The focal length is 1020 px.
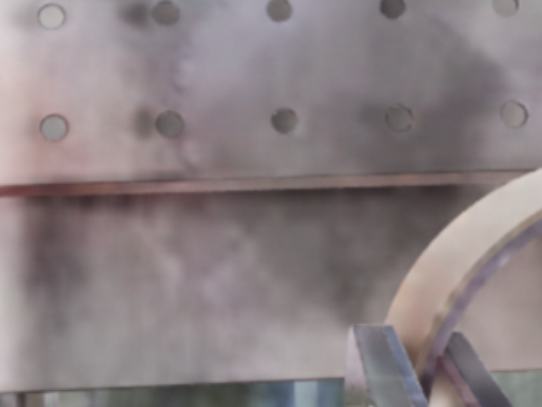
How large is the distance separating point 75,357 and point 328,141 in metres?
0.075

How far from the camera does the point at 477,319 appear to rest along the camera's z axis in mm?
237

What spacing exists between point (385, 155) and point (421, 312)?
0.072 metres

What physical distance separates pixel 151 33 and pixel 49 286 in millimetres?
62

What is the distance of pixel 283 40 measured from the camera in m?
0.231

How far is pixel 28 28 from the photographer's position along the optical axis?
227mm

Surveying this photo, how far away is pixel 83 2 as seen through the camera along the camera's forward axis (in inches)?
9.02

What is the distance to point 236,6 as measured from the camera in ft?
0.759

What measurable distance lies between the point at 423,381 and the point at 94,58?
0.367 ft

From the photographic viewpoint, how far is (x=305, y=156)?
0.745ft

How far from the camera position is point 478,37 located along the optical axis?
23.4 cm

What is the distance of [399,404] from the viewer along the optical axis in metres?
0.138

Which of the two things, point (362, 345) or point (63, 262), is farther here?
point (63, 262)

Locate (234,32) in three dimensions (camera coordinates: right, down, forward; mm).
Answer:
(-8, -38, 230)

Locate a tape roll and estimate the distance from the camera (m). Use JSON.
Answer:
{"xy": [442, 272], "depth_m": 0.163}

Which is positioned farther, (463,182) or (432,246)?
(463,182)

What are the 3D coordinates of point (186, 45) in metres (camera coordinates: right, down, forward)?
(-0.019, -0.035, 0.229)

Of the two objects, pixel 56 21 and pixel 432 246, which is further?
pixel 56 21
